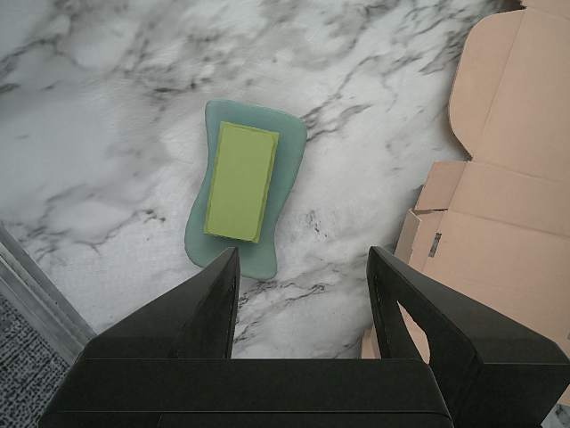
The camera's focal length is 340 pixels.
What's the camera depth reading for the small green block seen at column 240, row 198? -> 7.4 inches.
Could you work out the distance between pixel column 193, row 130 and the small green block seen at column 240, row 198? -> 2.9 inches.
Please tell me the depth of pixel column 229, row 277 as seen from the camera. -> 4.7 inches.
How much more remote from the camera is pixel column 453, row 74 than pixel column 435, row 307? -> 5.8 inches.
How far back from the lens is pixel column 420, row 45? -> 9.0 inches.
